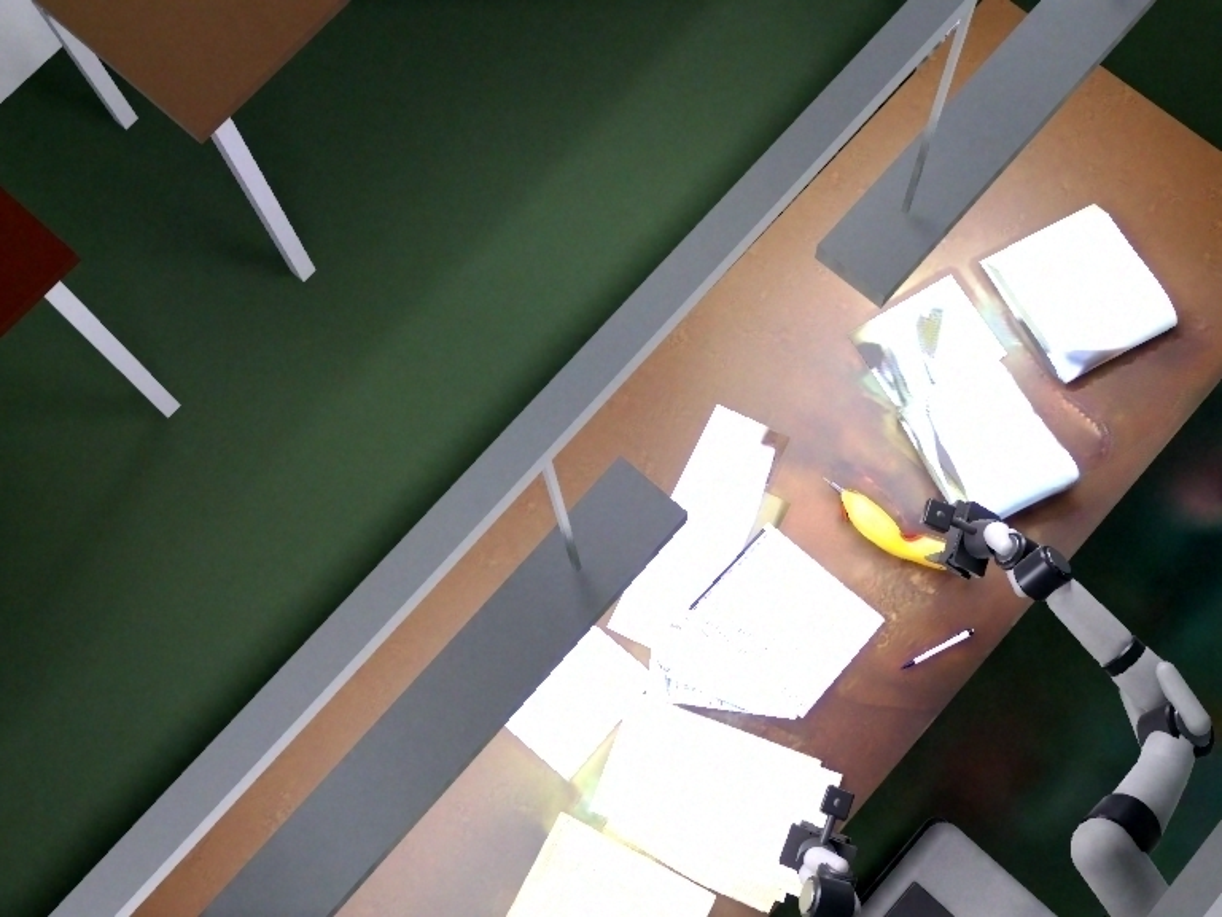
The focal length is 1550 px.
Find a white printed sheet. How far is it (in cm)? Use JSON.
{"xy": [810, 620], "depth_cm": 250.1}
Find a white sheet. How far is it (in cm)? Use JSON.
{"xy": [719, 468], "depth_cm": 258.2}
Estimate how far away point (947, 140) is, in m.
2.027
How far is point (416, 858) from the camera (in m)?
2.425
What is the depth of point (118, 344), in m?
3.159
